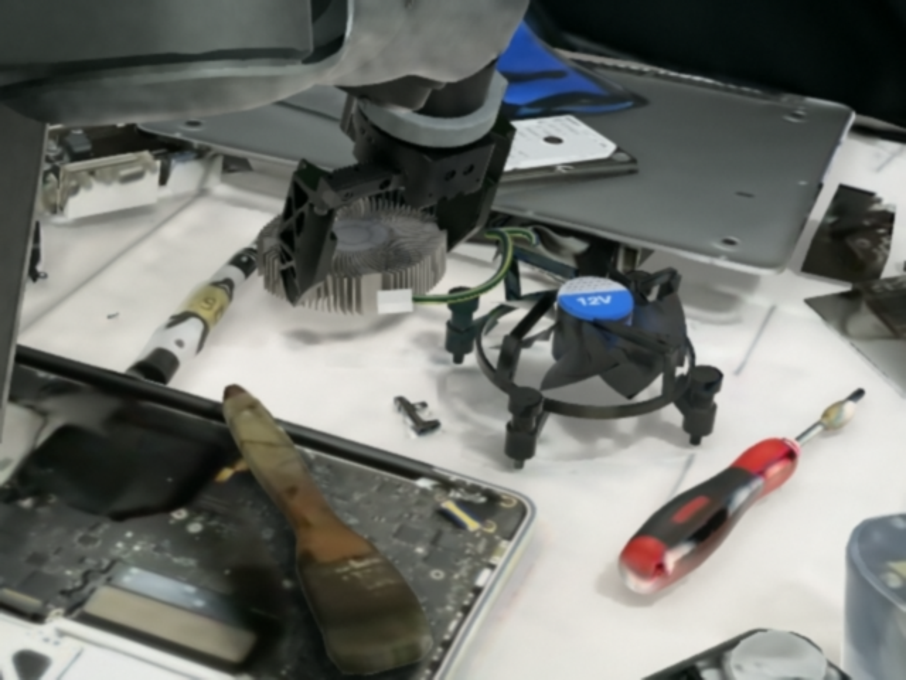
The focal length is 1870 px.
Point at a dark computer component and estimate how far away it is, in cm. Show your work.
Position in the image: (840, 234)
Opposite edges: (818, 226), (890, 243)
Size in the image = sqrt((890 - 818)**2 + (243 - 226)**2) = 74 px
Physical size ~ 3.7 cm
Depth = focal length * physical size / size in the image = 1870 * 3.7 / 74 = 93.5 cm
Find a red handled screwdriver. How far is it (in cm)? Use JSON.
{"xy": [750, 478], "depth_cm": 76.1}
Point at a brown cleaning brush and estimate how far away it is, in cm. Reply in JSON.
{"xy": [341, 599], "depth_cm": 68.2}
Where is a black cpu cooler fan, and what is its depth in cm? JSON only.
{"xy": [627, 337], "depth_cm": 78.9}
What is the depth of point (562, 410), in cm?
78.2
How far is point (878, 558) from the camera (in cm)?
64.8
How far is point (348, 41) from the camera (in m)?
0.410
